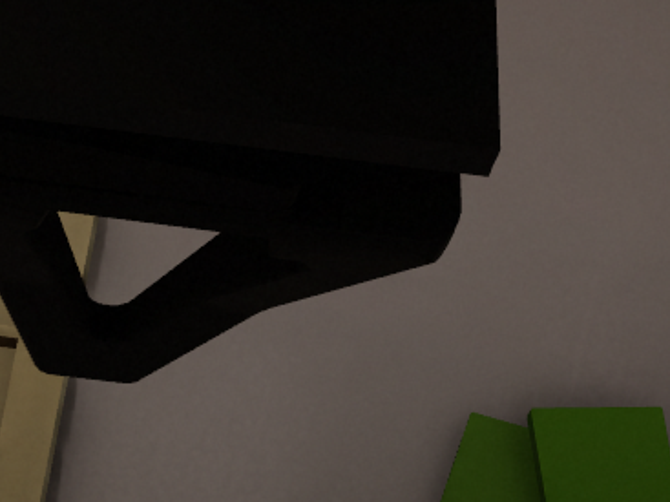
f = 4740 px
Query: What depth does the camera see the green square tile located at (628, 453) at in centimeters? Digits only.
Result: 83.7
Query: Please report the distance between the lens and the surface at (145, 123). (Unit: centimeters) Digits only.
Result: 55.3
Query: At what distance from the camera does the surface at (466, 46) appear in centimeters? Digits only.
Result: 56.6
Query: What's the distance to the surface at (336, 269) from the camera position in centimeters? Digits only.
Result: 59.7
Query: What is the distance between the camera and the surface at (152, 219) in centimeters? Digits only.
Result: 58.0
